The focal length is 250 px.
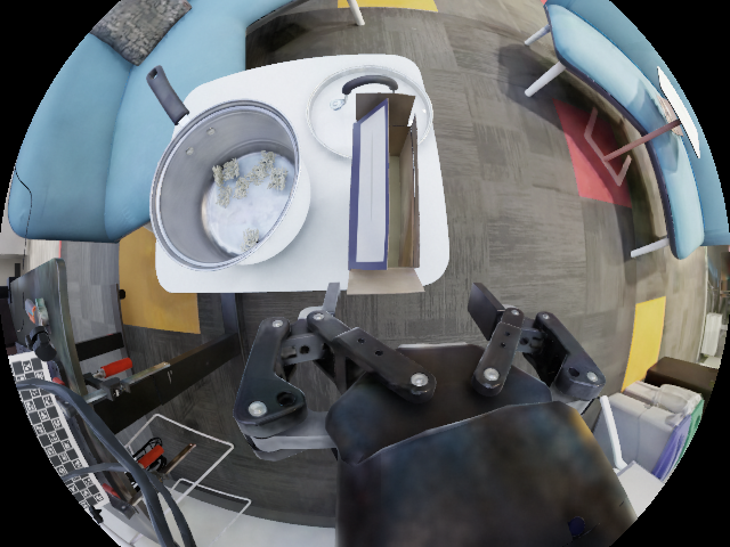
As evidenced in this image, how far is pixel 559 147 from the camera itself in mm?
909

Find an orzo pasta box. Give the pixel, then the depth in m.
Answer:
(397, 239), 0.222 m

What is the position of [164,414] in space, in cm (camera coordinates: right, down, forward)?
(-109.8, 77.3, 92.4)

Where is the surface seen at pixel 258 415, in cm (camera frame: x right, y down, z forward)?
(-3.1, 4.2, 6.2)

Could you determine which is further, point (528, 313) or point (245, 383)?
point (528, 313)

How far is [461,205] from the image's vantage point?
0.913 metres

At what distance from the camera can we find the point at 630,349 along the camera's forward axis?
3.050 ft

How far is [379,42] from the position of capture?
2.947ft

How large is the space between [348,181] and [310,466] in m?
1.226

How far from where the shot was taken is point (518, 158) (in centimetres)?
91.0

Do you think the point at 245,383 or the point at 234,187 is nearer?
the point at 245,383

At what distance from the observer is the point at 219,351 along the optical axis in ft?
2.302

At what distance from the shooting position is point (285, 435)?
2.52 inches

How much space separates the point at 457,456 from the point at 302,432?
51mm

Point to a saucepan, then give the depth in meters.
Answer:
(276,214), 0.286 meters

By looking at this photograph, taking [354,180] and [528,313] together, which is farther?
[528,313]

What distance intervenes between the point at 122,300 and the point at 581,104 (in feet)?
9.576

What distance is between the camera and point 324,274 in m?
0.294

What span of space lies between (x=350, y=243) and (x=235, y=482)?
158.0 centimetres
